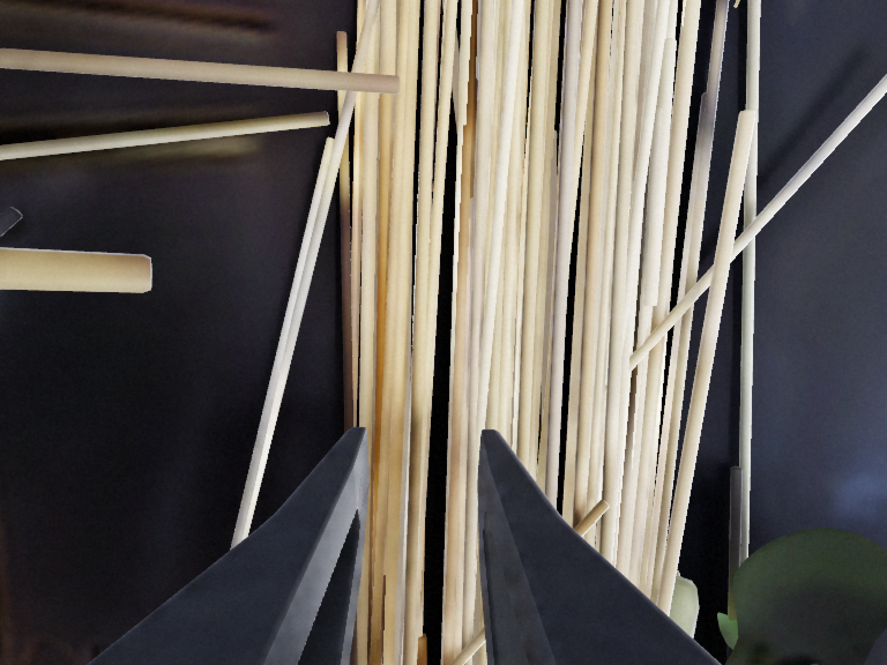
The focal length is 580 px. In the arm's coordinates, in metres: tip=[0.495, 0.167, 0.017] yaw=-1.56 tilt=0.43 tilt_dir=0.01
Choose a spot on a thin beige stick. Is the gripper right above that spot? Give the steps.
Thin beige stick: at (559, 322)
Spot straight below the gripper: (425, 431)
Gap right in the image ≈ 0.027 m
Gap up in the image ≈ 0.024 m
Image right, in the arm's axes = (cos(yaw), sin(yaw)) = (cos(-1.56), sin(-1.56)) = (0.011, -1.000)
Image up, in the arm's axes = (-sin(yaw), cos(yaw)) = (1.000, 0.011)
Move = gap right × image right + gap up × image up = 0.027 × (0.011, -1.000) + 0.024 × (1.000, 0.011) = (0.024, -0.027) m
New position = tip + move = (0.495, 0.167) + (0.024, -0.027) = (0.519, 0.140) m
Distance to move = √(0.024² + (-0.027)²) = 0.036 m
Lined up (within 0.02 m)? 0.036 ≥ 0.02, so no
